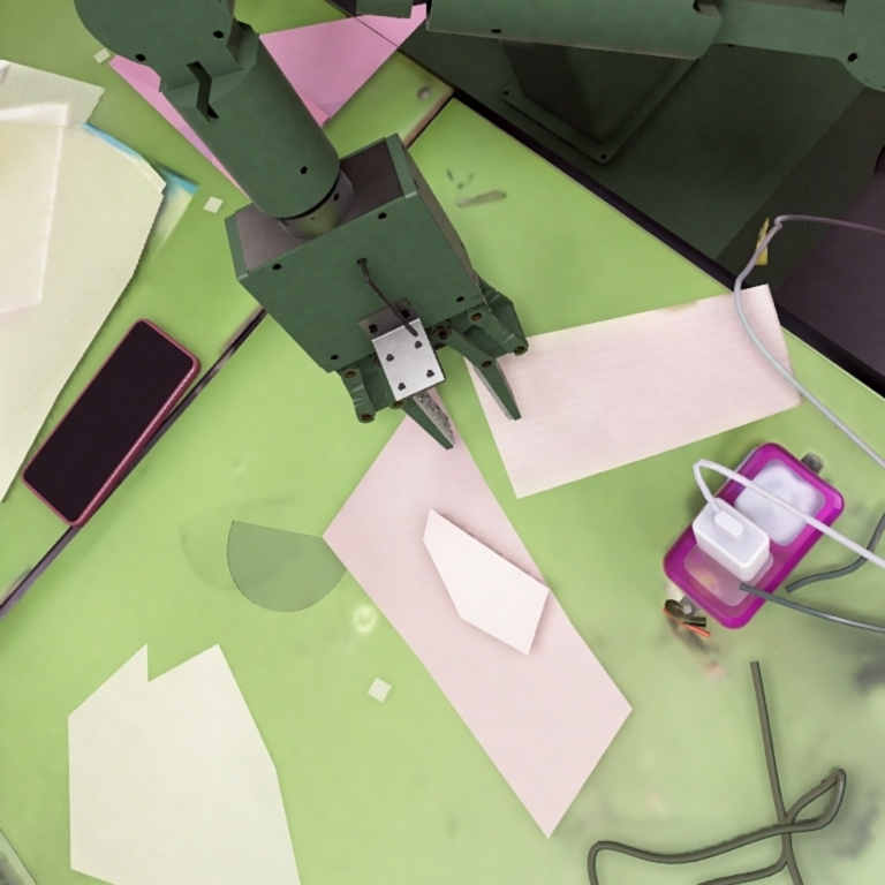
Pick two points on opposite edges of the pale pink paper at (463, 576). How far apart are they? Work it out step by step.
True size ≈ 24.1 cm
Edges: (375, 459), (600, 758)
Size in pixels = sqrt((600 - 375)^2 + (758 - 459)^2) = 374 px
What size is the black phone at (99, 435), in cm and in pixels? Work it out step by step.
True size ≈ 15.6 cm
Edges: (47, 506), (173, 338)
Size in pixels = sqrt((173 - 47)^2 + (506 - 338)^2) = 210 px
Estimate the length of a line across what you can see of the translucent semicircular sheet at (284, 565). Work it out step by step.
True size ≈ 5.5 cm
Edges: (276, 611), (291, 531)
Size in pixels = sqrt((291 - 276)^2 + (611 - 531)^2) = 81 px
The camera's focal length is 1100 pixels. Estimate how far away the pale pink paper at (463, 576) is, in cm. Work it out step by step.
Depth = focal length * true size / size in pixels = 1100 * 24.1 / 374 = 70.9 cm
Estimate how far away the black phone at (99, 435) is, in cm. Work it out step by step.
Depth = focal length * true size / size in pixels = 1100 * 15.6 / 210 = 81.7 cm
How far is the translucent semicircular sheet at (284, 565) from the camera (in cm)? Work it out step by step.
Depth = focal length * true size / size in pixels = 1100 * 5.5 / 81 = 74.7 cm
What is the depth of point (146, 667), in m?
0.763
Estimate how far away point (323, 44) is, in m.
0.865
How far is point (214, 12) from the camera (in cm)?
39.2
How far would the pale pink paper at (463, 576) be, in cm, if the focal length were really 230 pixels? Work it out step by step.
Depth = focal length * true size / size in pixels = 230 * 24.1 / 374 = 14.8 cm
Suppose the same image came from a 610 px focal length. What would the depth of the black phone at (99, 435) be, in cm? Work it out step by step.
Depth = focal length * true size / size in pixels = 610 * 15.6 / 210 = 45.3 cm
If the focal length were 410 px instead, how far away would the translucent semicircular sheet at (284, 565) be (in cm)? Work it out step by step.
Depth = focal length * true size / size in pixels = 410 * 5.5 / 81 = 27.8 cm
